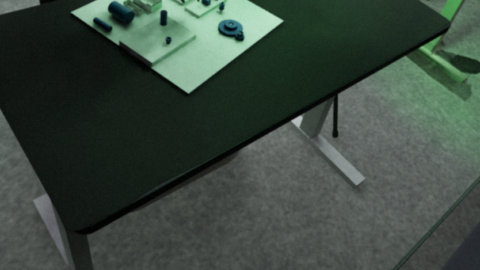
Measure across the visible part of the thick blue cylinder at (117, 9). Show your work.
Real size: about 6.6 cm
Opposite edges: (109, 4), (132, 19)
Size in pixels = sqrt((132 - 109)^2 + (19 - 4)^2) = 27 px
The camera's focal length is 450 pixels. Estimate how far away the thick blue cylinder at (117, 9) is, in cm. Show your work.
Distance from the camera = focal length * real size / size in pixels = 450 * 6.6 / 27 = 110.0 cm
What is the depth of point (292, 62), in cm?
110.9
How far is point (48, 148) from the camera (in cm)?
81.7
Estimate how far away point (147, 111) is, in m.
0.917
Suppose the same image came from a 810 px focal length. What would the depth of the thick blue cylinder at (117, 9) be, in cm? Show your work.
Distance from the camera = focal length * real size / size in pixels = 810 * 6.6 / 27 = 198.0 cm
